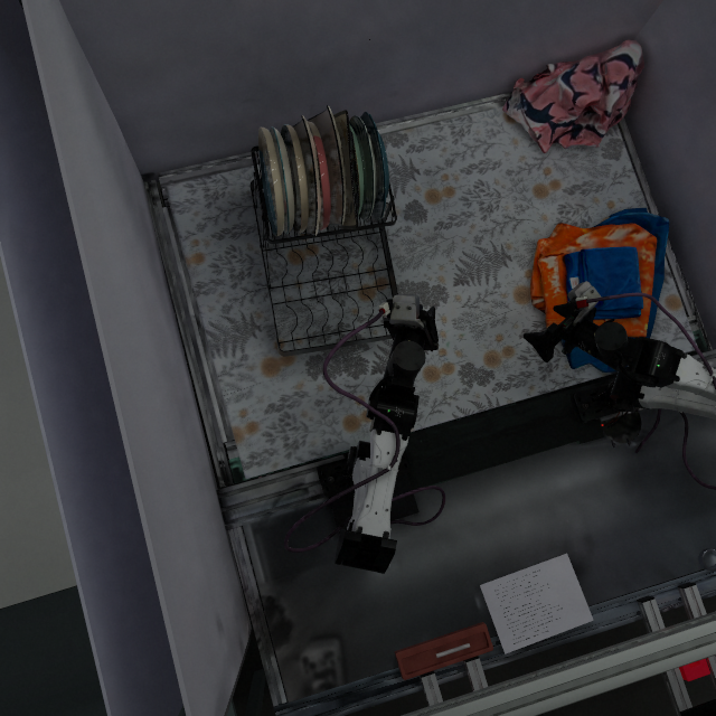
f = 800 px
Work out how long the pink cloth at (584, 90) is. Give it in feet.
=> 1.0 ft.
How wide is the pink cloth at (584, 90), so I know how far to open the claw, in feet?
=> 0.7 ft.
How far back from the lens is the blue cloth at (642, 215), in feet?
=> 6.1 ft.
